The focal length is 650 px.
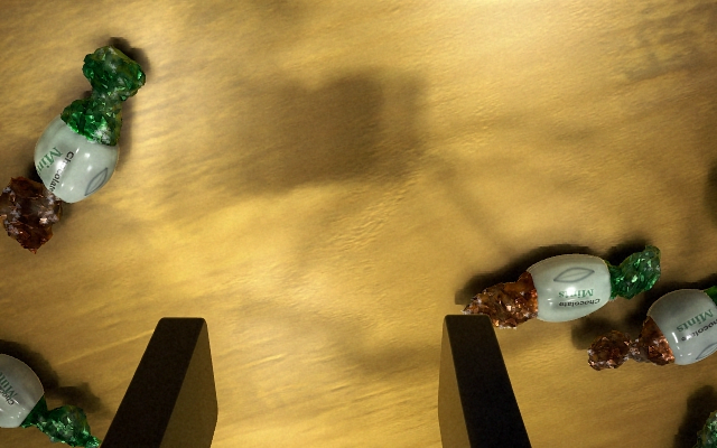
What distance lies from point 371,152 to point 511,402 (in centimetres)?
11.1

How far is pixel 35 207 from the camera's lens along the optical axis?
17.6 cm

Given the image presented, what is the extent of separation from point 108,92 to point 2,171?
47mm

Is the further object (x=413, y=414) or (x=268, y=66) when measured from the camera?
(x=413, y=414)

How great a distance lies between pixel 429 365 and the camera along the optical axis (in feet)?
0.721

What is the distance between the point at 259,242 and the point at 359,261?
3.1 centimetres

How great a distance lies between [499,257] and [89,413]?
149mm

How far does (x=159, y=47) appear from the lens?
17.2 centimetres

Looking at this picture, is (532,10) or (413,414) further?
(413,414)

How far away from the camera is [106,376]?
219 millimetres

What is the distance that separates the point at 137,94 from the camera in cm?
17.7

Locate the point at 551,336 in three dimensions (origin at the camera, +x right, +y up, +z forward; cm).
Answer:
(6.4, -3.7, 21.5)

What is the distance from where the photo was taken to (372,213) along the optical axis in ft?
0.637

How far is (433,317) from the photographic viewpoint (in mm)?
211

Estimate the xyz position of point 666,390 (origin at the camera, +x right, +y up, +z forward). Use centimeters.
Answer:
(10.6, -5.8, 22.6)

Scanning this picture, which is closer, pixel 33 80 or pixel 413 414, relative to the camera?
pixel 33 80

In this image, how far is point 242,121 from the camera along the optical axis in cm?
18.1
